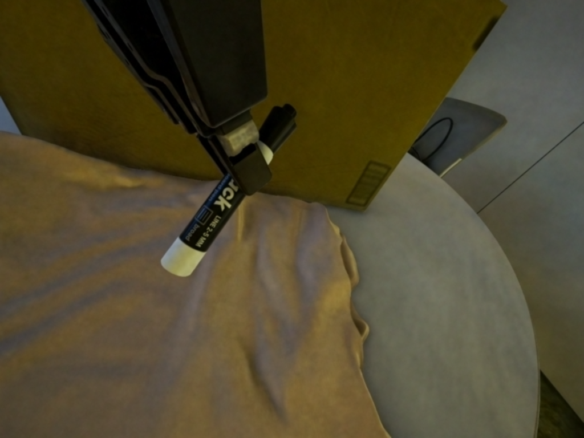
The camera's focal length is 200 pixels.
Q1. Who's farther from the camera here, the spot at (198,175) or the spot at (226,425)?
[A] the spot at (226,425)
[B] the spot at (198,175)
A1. B

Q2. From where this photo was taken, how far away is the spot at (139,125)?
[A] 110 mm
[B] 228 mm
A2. B

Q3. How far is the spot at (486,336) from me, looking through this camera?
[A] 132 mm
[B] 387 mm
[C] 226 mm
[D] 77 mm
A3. C

